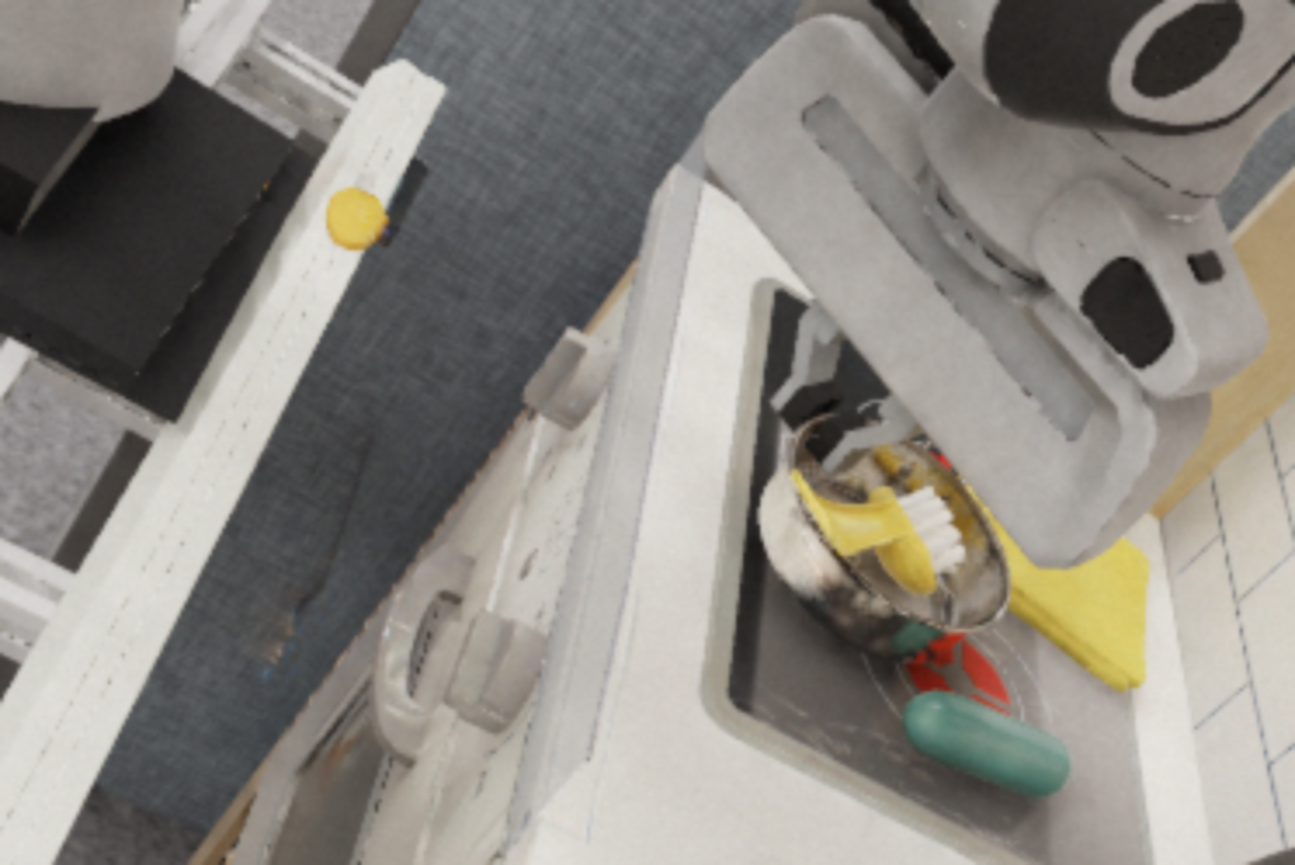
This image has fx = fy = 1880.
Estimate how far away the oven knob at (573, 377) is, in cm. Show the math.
Physical span ≈ 3.9 cm
Opposite edges: (545, 417), (600, 340)
Span in the image = √((600 − 545)² + (417 − 340)²) = 95 px
Distance from the camera = focal length × physical span ÷ span in the image = 1880 × 3.9 ÷ 95 = 77.2 cm
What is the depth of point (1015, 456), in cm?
61.0
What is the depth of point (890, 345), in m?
0.626
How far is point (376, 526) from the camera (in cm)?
107.7
